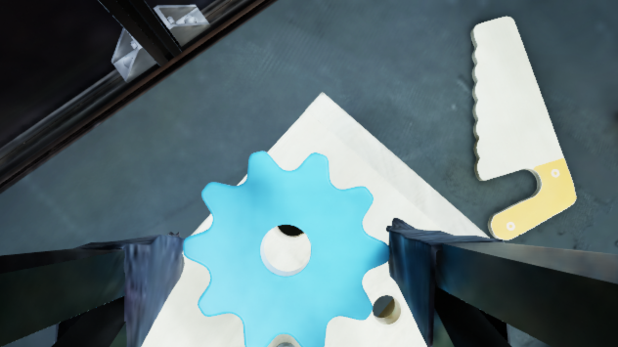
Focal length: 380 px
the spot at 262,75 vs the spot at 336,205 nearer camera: the spot at 336,205
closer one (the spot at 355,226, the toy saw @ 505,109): the spot at 355,226
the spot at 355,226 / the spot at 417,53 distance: 10.2 in
